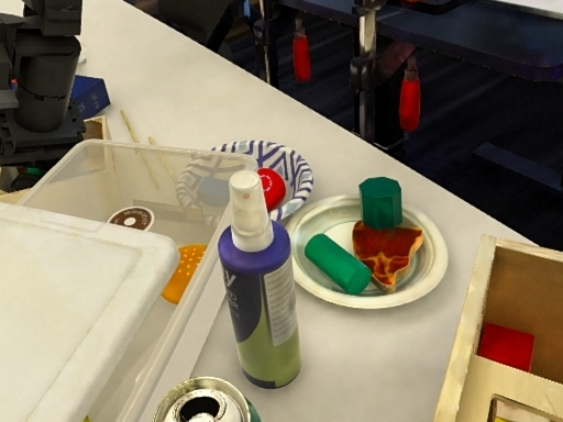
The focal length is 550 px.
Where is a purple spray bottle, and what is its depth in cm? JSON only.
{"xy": [256, 278], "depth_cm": 36.4}
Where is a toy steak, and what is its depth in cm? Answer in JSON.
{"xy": [386, 270], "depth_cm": 49.2}
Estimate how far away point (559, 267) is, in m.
0.326
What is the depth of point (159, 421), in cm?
30.1
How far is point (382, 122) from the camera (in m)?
0.835
